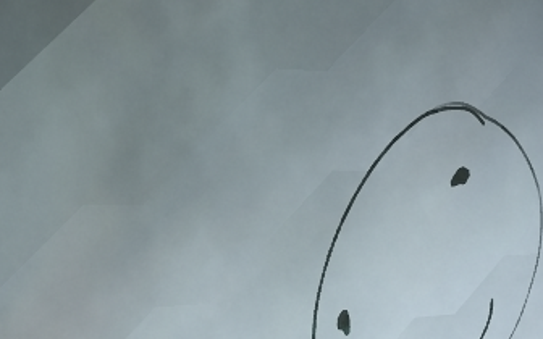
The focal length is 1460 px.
Q: the depth at the point at (10, 320), in centimeters?
A: 66.3
Q: depth of the point at (102, 16)
In centimeters, please.
A: 65.5
Q: please estimate depth for the point at (2, 328)
In centimeters, please.
A: 66.2
Q: What's the distance from my viewpoint to the point at (411, 183), in centimeters?
A: 82.0
Q: What's the depth of the point at (411, 102) in this frame, in centimeters?
A: 80.4
Q: the depth at the point at (180, 238), in centimeters?
A: 71.8
Q: Length of the straight line joining the point at (2, 328) and the point at (10, 320), in centimeters?
A: 0.5
Q: The point at (445, 102) is how far from the camera, in centimeters?
A: 82.2
